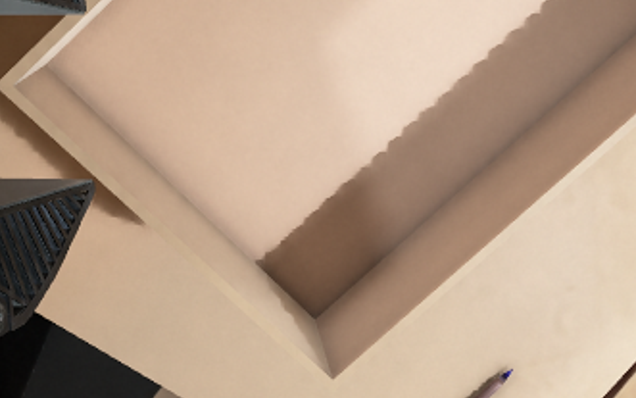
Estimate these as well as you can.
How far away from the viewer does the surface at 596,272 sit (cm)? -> 64.7 cm
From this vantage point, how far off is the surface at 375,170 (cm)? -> 48.4 cm
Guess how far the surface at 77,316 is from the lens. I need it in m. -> 0.598 m
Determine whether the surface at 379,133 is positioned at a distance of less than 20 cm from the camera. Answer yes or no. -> no
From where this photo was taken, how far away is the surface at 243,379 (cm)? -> 63.2 cm
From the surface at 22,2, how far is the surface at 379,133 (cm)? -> 32.8 cm
